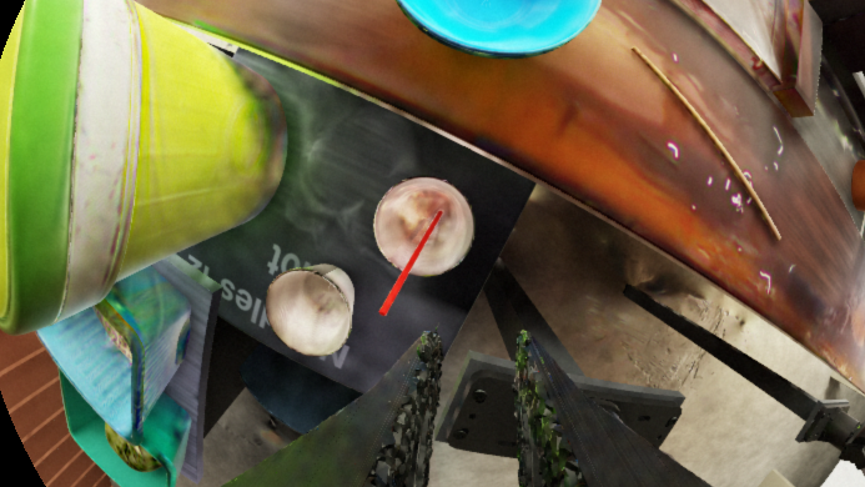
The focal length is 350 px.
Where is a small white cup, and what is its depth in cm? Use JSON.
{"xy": [322, 319], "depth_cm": 36.6}
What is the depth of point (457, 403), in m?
0.223
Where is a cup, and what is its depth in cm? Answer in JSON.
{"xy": [422, 220], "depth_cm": 36.9}
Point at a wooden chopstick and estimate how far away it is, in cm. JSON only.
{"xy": [668, 83], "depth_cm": 21.9}
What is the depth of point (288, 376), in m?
0.692
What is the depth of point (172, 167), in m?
0.152
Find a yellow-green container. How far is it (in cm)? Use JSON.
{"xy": [220, 142], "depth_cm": 20.2}
